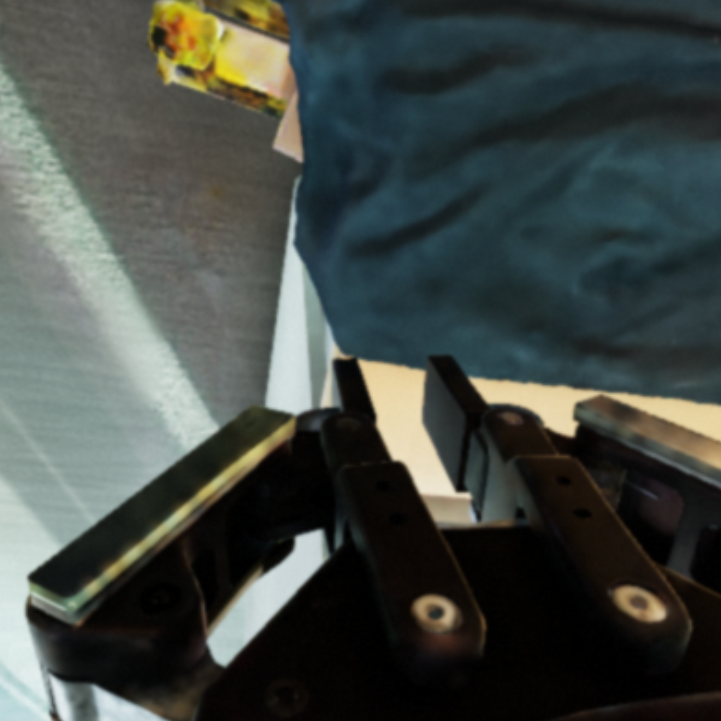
(1) Tell the distance of the fingers tips to the point at (583, 133). (Unit: centimeters)
Solution: 14.7 centimetres
(2) which way in the cam pic up or down so the jaws face the point at (537, 109)
Solution: up
(3) Would a 23 centimetres advance of the TCP along its approach vector fall short of the point at (537, 109)? Reply YES or NO.
Solution: NO
(4) How far should you strafe to line up with the point at (537, 109), in centimeters?
Solution: right by 7.0 centimetres
